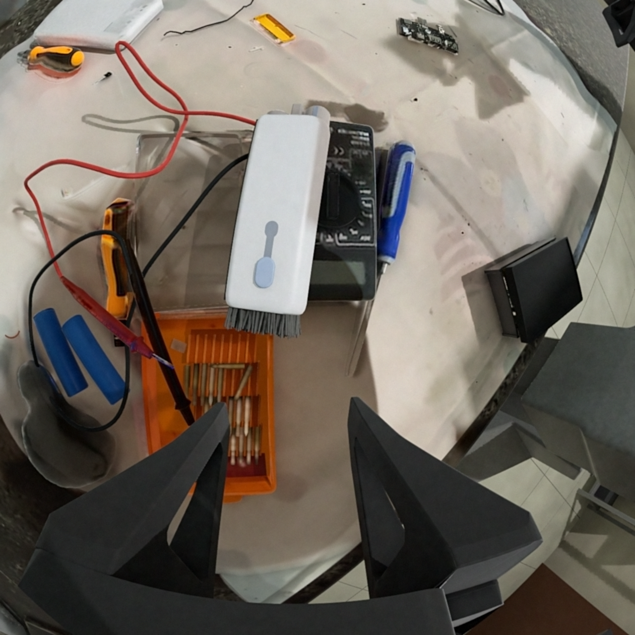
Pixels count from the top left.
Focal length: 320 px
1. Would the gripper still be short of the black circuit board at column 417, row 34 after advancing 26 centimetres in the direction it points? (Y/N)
N
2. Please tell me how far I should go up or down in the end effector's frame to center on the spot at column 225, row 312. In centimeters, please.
up by 0.4
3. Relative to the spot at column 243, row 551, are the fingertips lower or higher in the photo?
higher
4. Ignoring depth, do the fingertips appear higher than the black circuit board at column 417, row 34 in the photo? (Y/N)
N
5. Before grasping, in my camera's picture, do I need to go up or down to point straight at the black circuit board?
up
